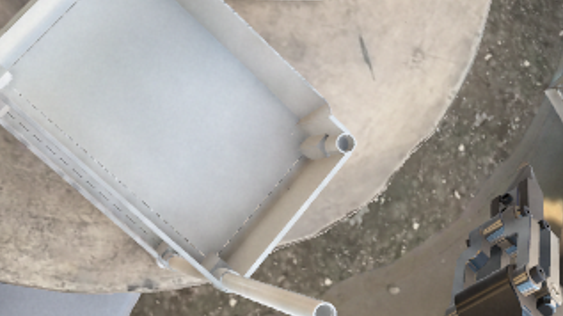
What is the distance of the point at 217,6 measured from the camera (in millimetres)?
784

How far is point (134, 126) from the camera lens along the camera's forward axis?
2.570 feet

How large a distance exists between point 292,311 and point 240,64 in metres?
0.320

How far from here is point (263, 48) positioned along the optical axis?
0.793 meters

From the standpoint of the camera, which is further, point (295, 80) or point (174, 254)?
point (174, 254)

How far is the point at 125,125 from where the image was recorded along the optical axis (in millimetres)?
781

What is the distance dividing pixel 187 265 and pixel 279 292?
0.302m

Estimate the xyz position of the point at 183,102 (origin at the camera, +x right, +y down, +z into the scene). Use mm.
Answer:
(-86, -49, 797)

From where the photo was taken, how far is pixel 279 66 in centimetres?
79.8

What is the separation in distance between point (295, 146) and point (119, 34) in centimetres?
18.4

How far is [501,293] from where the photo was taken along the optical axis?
311mm

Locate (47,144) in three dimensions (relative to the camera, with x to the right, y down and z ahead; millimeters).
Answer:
(-257, -15, 1004)

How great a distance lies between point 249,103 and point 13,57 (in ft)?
0.669

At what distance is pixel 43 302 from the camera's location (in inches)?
52.57

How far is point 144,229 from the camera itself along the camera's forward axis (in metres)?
1.030

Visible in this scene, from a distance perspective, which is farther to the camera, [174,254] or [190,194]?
[174,254]

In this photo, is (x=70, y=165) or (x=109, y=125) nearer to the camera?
(x=109, y=125)
